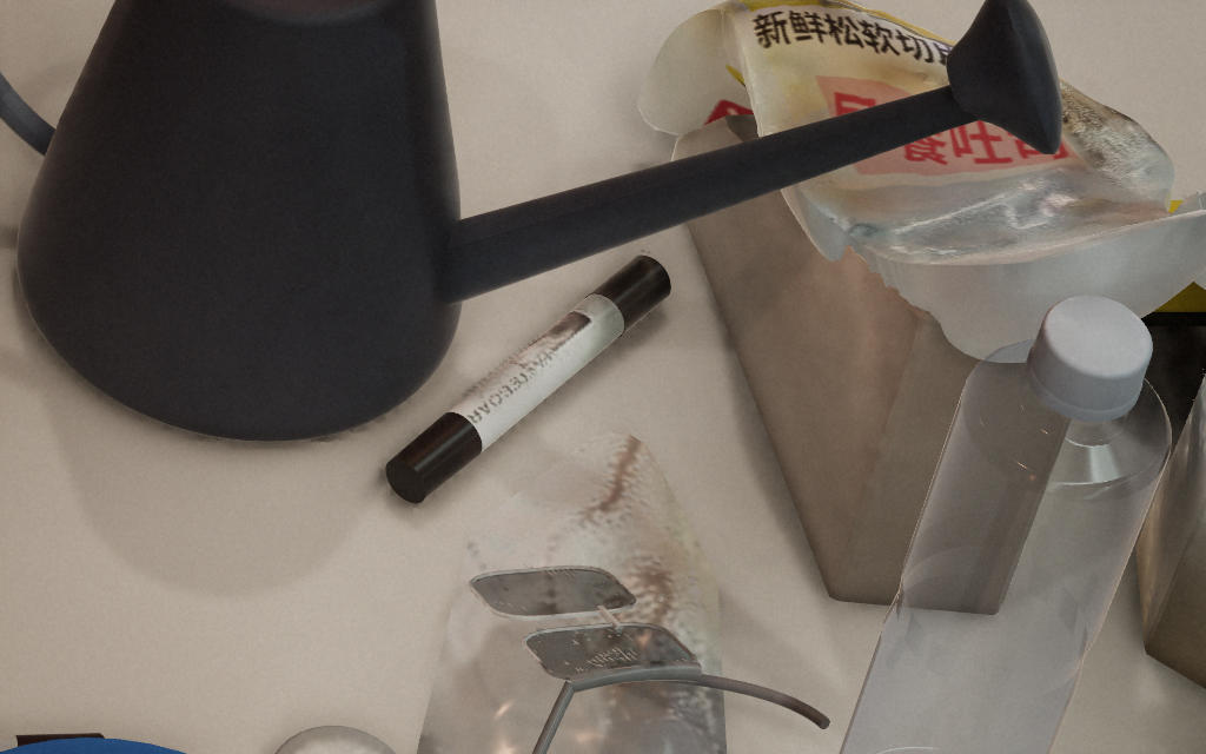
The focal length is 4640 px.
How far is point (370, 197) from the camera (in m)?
1.475
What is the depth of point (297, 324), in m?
1.495
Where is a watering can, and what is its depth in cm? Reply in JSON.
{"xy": [290, 196], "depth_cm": 146.2}
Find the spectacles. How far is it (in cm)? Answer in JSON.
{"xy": [581, 656], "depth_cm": 140.9}
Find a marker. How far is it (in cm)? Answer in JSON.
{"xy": [466, 427], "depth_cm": 152.8}
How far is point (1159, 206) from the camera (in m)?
1.466
